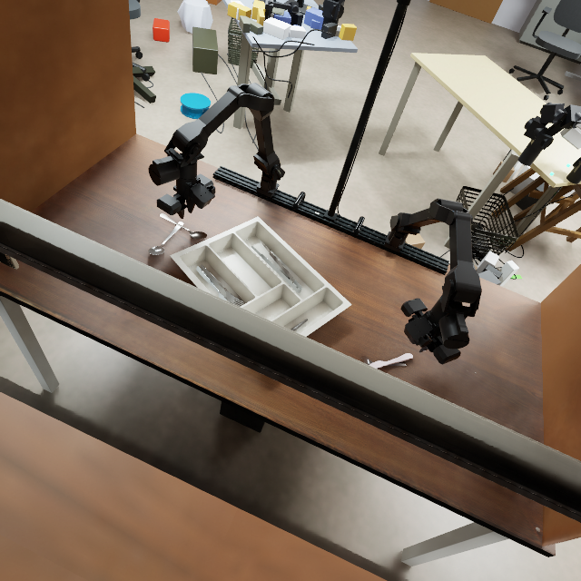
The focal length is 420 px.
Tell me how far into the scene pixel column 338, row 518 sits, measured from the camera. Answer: Roughly 5 ft.
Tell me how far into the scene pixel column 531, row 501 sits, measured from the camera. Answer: Roughly 3 ft.
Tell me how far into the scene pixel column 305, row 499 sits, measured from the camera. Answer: Roughly 5 ft.
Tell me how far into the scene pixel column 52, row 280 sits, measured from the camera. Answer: Roughly 4 ft.
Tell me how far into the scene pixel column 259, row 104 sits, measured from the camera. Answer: Roughly 4 ft.
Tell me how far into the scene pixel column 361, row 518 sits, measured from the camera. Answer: Roughly 5 ft.
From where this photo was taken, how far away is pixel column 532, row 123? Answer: Roughly 6 ft.
